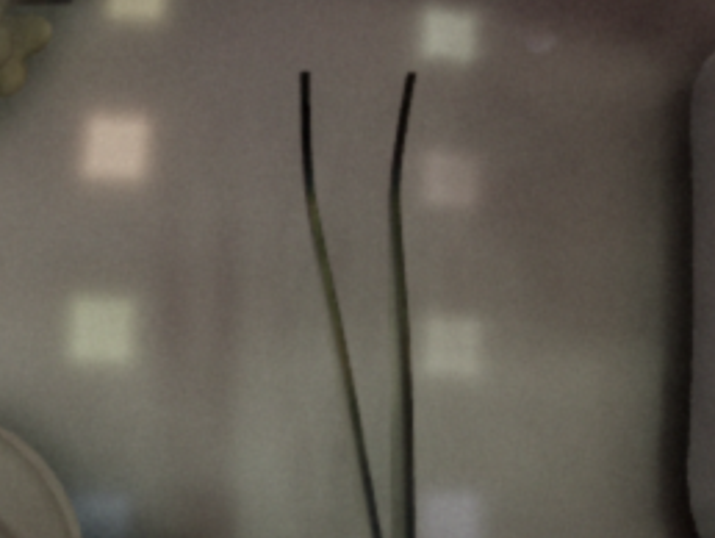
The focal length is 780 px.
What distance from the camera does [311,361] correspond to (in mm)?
162

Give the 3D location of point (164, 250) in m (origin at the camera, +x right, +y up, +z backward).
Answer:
(-0.040, 0.004, -0.158)

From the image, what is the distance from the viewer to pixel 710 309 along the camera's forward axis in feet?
0.554

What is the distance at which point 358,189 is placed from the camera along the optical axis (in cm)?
17.3

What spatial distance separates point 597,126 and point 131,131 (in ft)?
0.378

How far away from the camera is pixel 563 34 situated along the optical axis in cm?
19.9

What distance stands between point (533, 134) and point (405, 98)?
80 mm

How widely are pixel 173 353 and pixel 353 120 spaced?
0.066 m

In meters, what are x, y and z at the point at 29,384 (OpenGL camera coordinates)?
(-0.065, -0.021, -0.145)

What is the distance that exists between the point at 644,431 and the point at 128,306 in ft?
0.410

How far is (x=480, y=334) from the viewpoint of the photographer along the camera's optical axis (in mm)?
174

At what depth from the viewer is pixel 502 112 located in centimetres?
18.8

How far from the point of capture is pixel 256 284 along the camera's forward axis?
0.162m

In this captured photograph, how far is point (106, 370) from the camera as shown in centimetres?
15.0

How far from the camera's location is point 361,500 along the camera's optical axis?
4.29 inches

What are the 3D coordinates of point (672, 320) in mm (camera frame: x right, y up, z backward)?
(81, -12, -190)
